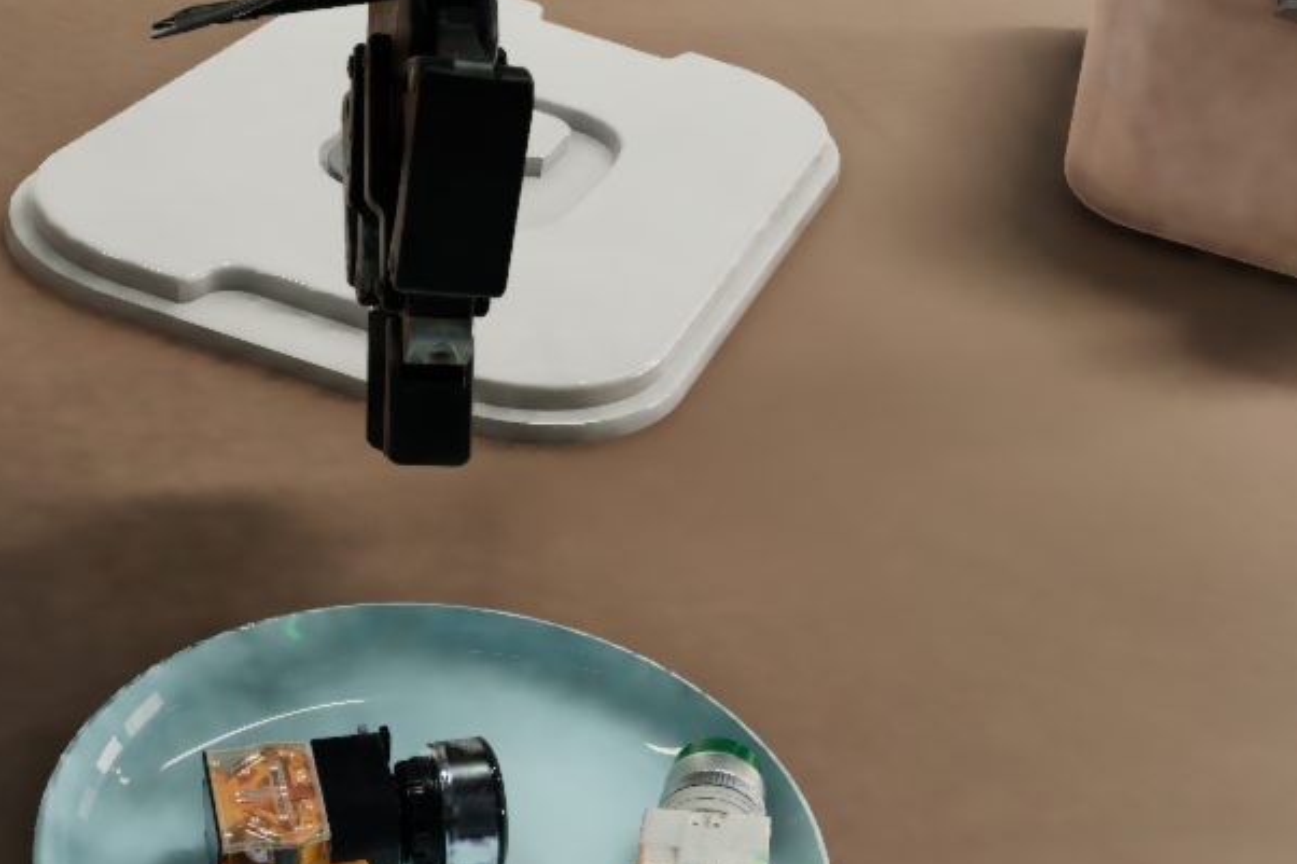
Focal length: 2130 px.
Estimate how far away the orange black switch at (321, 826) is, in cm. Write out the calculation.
Real span ~ 6.7 cm
Edge pixels: (207, 846), (505, 796)
Apparent span = sqrt((505 - 207)**2 + (846 - 796)**2) = 302 px
Distance = focal length * real span / apparent span = 2130 * 6.7 / 302 = 47.3 cm
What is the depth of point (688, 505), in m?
0.679
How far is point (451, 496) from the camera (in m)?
0.653
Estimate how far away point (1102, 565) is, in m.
0.704
